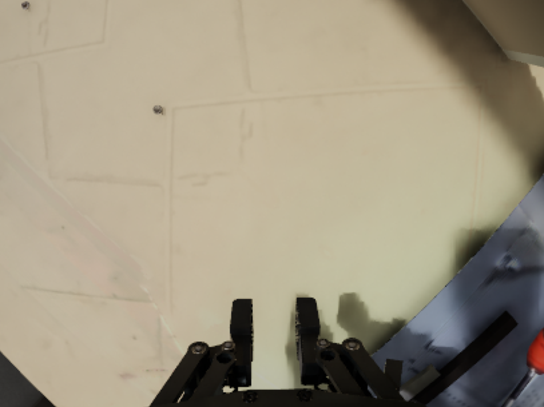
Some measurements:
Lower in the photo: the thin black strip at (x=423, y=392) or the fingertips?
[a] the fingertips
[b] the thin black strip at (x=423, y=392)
b
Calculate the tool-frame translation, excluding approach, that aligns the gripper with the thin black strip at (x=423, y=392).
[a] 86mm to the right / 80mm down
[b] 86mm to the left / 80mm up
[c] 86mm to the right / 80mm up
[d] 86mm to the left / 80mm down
a
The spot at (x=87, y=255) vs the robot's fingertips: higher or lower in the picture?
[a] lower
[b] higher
b
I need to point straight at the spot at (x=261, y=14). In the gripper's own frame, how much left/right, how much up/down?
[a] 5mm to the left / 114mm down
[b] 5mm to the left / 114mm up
b
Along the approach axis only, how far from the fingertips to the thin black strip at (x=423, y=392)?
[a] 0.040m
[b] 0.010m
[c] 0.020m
c
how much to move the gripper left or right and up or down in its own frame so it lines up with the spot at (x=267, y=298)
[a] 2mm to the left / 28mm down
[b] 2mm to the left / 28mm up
a
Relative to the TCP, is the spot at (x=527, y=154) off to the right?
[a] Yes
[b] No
a
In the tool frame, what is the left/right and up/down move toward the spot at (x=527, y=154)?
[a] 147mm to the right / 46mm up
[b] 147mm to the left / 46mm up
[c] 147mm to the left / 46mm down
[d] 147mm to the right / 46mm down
a
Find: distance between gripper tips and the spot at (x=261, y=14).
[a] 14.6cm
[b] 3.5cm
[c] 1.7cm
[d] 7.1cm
a
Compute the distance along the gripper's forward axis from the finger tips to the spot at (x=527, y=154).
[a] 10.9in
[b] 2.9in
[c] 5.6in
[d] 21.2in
b
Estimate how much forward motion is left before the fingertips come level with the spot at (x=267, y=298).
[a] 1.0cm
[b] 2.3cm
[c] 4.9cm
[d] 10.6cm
c
